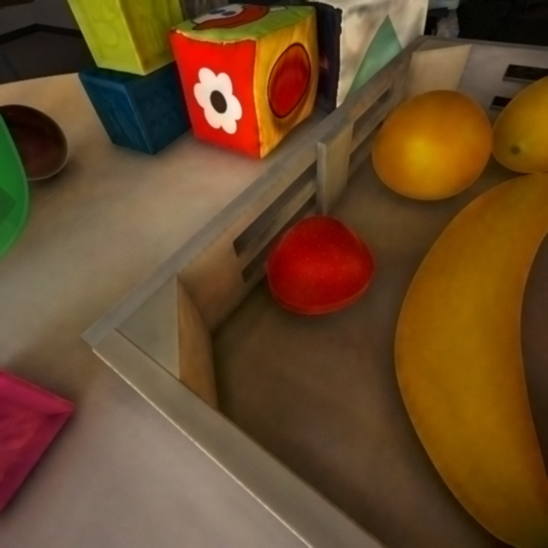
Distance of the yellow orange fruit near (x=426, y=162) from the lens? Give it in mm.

159 millimetres.

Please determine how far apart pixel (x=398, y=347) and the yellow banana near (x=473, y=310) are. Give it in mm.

28 millimetres.

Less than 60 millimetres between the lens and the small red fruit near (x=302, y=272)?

No.

